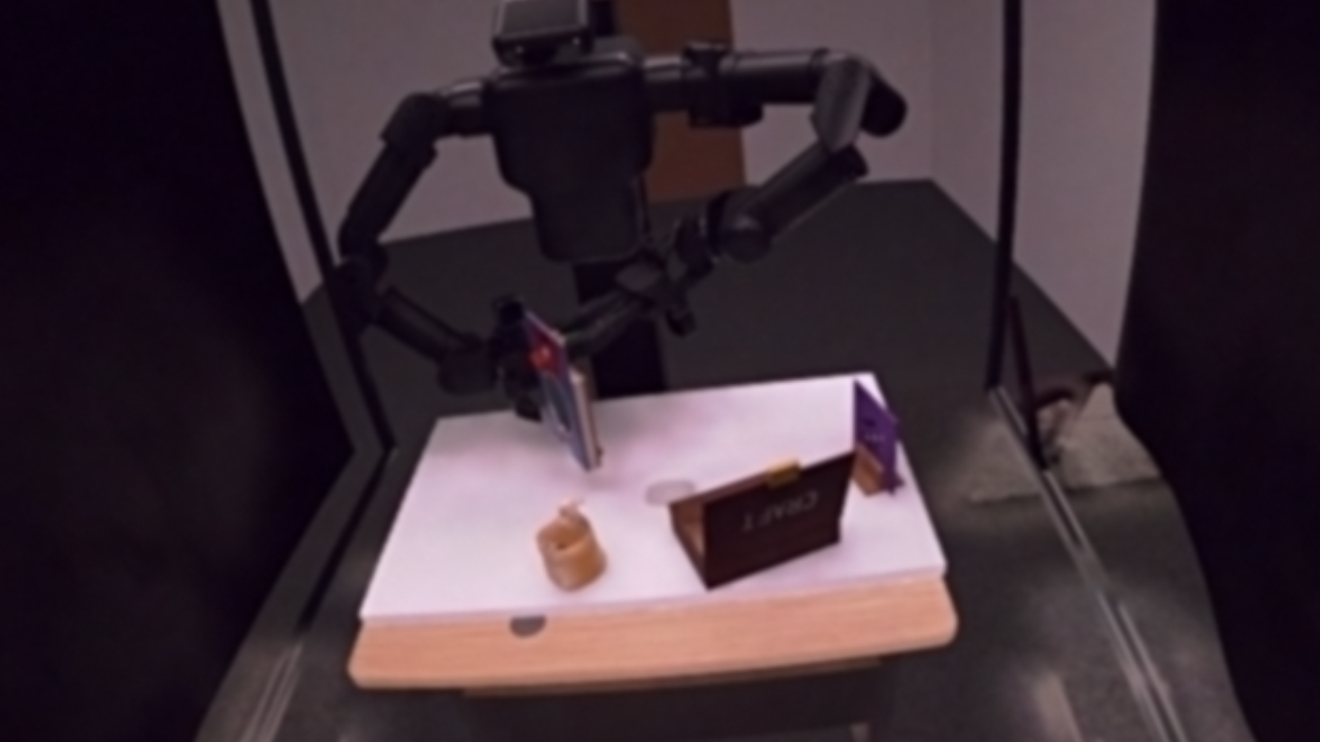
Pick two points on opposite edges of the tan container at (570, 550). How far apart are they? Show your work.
Real size ≈ 10.0 cm
Endpoints: (556, 516), (585, 586)
Apparent size = √((585 - 556)² + (586 - 516)²) = 76 px
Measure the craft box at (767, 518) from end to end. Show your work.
Real size ≈ 22.6 cm
Endpoints: (683, 549), (847, 490)
Apparent size = √((847 - 683)² + (549 - 490)²) = 174 px
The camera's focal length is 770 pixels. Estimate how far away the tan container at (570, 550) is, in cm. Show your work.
Distance = focal length · real size / apparent size = 770 · 10.0 / 76 = 101.3 cm
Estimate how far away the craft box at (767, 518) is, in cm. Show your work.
Distance = focal length · real size / apparent size = 770 · 22.6 / 174 = 100.0 cm
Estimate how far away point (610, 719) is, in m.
1.18
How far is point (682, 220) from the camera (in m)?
1.06
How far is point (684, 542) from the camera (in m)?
1.01
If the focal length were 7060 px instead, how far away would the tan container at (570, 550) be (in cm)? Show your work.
Distance = focal length · real size / apparent size = 7060 · 10.0 / 76 = 928.9 cm
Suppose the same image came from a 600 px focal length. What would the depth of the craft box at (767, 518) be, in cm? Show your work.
Distance = focal length · real size / apparent size = 600 · 22.6 / 174 = 77.9 cm
